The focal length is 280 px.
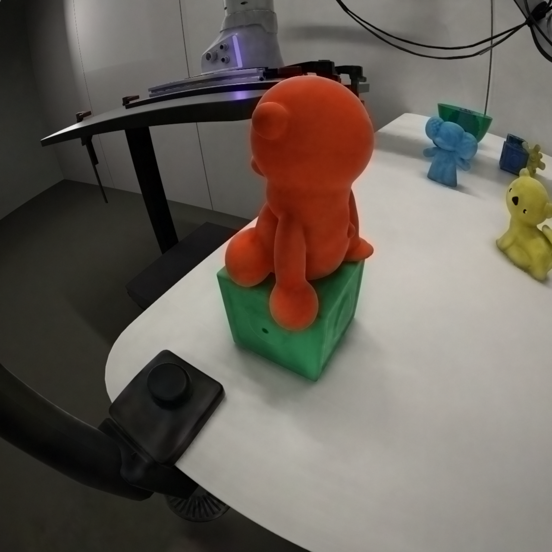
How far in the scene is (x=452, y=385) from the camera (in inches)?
4.99

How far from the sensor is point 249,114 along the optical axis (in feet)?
0.933

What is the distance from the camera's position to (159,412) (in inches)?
4.70

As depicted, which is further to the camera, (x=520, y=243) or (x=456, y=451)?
(x=520, y=243)

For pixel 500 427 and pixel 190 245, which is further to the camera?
pixel 190 245

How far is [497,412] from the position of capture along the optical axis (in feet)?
0.354

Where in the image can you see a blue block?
(513,152)

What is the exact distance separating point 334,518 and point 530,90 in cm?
125.0

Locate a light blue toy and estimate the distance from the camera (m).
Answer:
(450, 153), 0.300 m

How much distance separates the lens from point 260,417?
0.126m

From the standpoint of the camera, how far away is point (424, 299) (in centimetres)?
17.7

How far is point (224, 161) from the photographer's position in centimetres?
157.1

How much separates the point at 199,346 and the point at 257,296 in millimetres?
66

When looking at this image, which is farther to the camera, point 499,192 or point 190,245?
point 190,245

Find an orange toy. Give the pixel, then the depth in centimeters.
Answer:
(297, 144), 6.8 centimeters

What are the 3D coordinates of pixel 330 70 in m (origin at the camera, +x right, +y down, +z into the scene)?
(0.087, -0.327, 0.358)

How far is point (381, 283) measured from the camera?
0.192 m

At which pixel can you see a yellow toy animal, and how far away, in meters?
(525, 196), 0.167 meters

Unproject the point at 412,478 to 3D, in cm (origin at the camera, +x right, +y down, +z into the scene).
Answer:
(6.2, 9.2, 9.4)

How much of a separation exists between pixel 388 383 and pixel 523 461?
95 mm

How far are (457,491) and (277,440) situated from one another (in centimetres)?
9.2
